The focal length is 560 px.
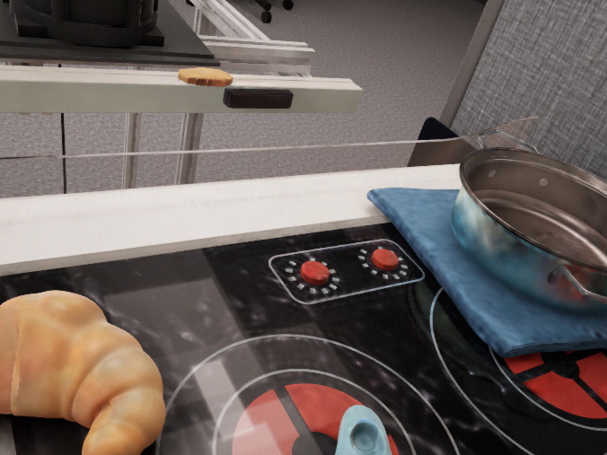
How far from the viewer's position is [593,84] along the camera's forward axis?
1.348 feet

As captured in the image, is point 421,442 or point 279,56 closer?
point 421,442

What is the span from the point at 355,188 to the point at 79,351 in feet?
0.61

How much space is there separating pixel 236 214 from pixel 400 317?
8.8 cm

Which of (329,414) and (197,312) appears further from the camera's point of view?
(197,312)

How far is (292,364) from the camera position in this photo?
0.610ft

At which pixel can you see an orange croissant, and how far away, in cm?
(54, 334), 14.4 cm

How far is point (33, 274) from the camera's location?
191 millimetres

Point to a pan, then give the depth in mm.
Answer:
(502,207), 296 mm

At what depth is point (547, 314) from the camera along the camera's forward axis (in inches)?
9.08

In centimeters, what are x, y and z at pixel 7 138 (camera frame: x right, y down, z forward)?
(-74.6, -22.4, 140.8)

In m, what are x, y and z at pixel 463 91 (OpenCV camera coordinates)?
(0.148, -0.125, 0.515)

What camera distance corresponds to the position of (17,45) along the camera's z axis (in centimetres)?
33.0

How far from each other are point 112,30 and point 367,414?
11.68 inches

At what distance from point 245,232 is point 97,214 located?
2.43 inches

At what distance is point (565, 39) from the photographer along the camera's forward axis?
0.43m

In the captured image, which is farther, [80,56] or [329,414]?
[80,56]

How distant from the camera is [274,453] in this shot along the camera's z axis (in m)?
0.16

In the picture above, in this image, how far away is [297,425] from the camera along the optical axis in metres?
0.17
